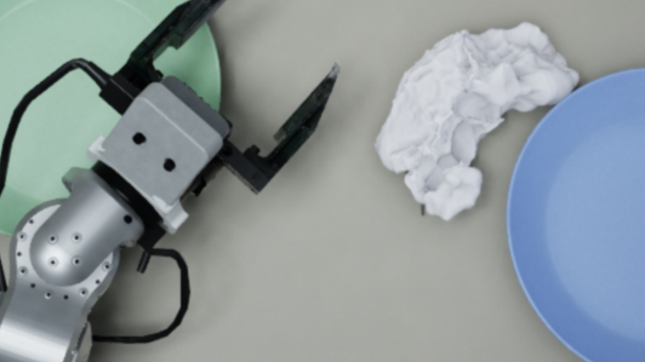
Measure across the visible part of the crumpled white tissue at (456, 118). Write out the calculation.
Actual span ≈ 12.7 cm
Endpoints: (405, 178), (536, 25)
Apparent span = sqrt((536 - 405)^2 + (178 - 25)^2) = 201 px
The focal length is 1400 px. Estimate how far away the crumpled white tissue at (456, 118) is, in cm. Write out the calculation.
Distance = focal length * actual span / apparent span = 1400 * 12.7 / 201 = 88.5 cm
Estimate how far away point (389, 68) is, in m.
0.87
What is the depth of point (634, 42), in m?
0.87
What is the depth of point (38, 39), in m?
0.87
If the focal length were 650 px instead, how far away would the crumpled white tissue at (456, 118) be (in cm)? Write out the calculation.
Distance = focal length * actual span / apparent span = 650 * 12.7 / 201 = 41.1 cm
